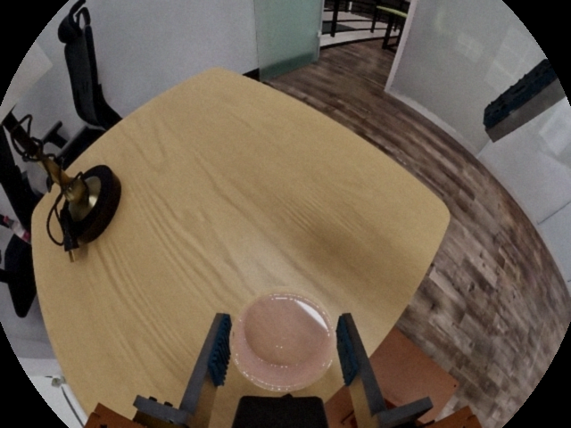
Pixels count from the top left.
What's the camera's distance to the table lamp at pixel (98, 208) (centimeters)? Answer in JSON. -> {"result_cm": 20.8}
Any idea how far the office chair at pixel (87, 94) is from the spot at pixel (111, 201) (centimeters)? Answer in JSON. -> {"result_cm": 94.3}
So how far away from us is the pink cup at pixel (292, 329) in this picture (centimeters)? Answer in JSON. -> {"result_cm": 9.4}
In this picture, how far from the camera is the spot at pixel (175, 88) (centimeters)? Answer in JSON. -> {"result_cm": 38.3}
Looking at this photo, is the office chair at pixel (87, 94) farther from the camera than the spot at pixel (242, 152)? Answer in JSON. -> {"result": true}
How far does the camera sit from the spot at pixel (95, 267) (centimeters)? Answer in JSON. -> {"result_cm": 19.6}
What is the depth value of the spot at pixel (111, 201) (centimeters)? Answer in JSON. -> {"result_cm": 22.4}
